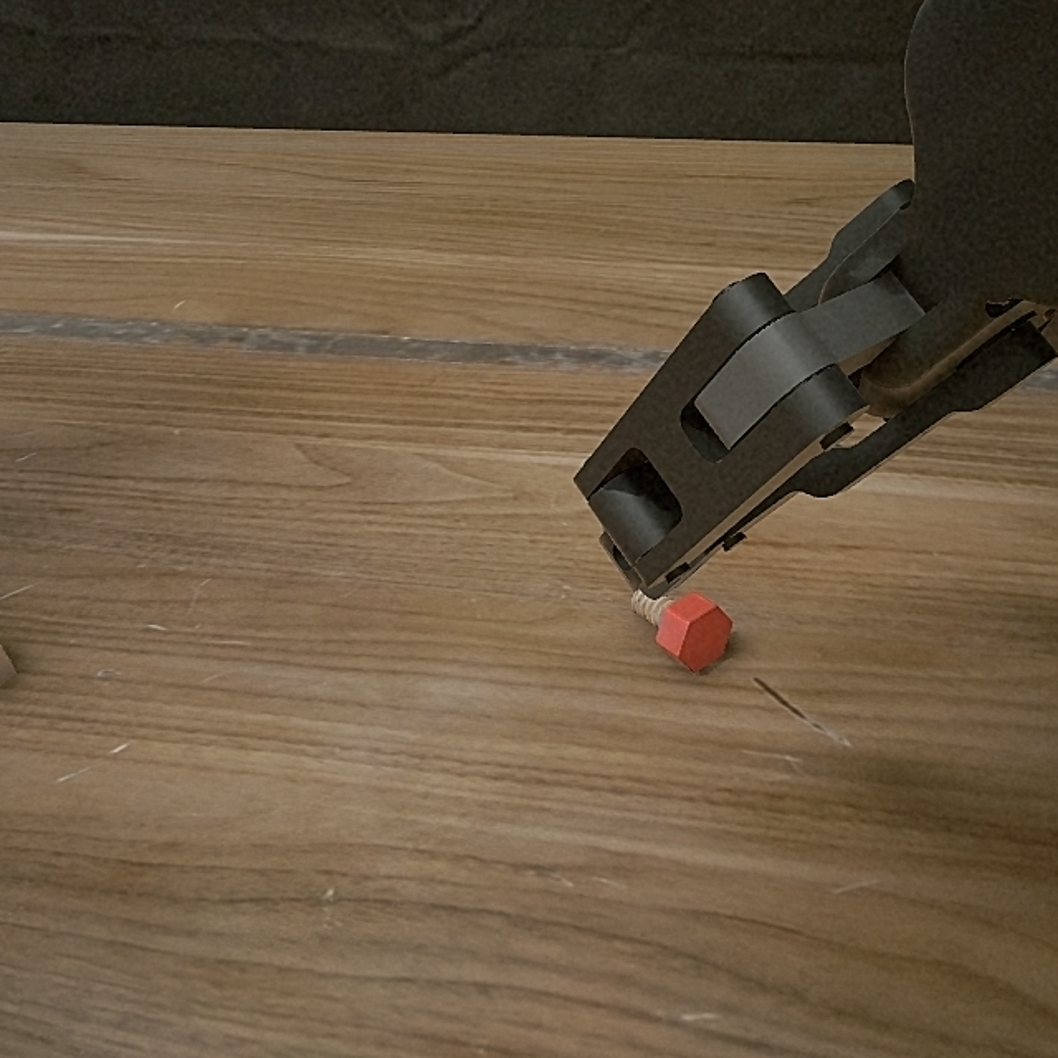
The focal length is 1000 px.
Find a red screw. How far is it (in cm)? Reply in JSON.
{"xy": [695, 629], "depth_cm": 33.1}
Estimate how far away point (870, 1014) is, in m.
0.260
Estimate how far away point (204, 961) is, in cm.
27.8
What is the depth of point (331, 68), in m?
0.700
